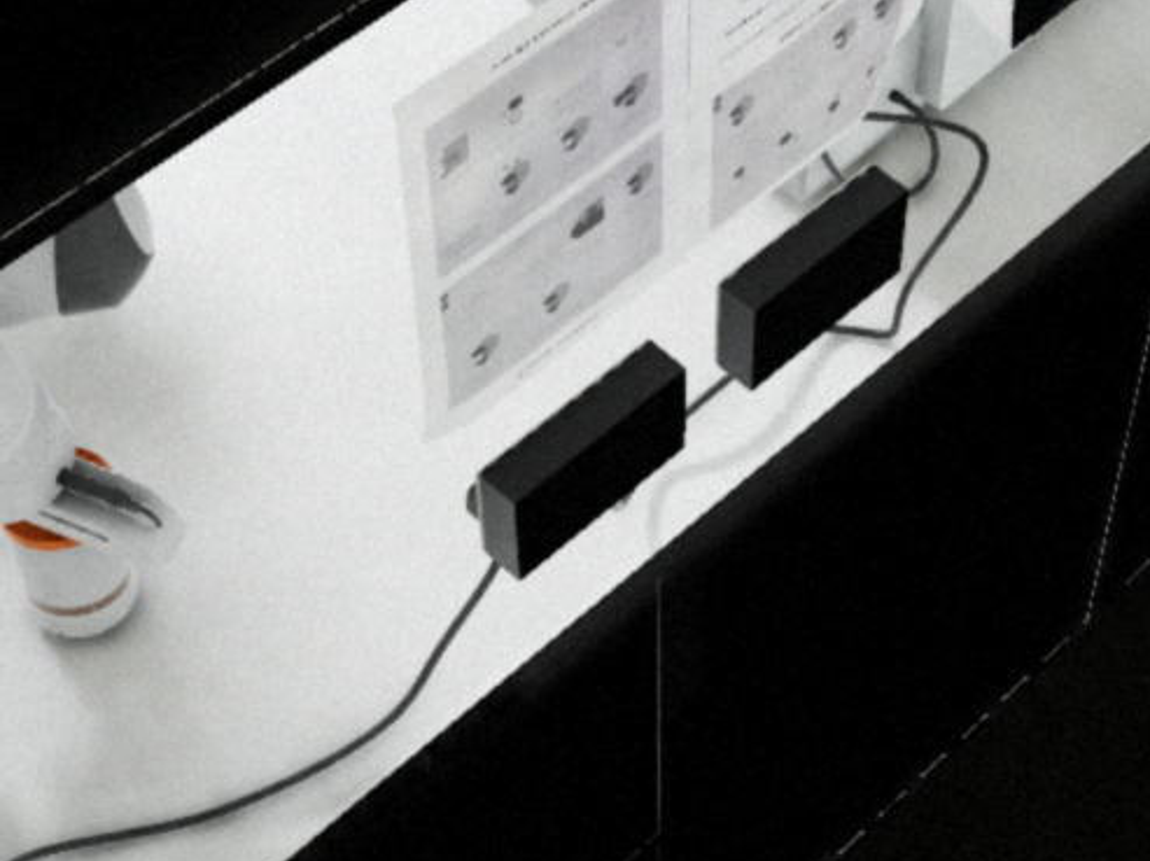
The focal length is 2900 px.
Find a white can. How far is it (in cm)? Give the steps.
Pixel: (73, 593)
Edge pixels: (21, 585), (135, 596)
Apparent size = sqrt((135 - 21)^2 + (596 - 585)^2) = 115 px
True size: about 7.5 cm
Distance from the camera = focal length * true size / apparent size = 2900 * 7.5 / 115 = 189.1 cm
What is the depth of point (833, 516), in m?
2.206
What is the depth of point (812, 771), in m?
2.517
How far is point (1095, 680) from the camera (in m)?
3.009
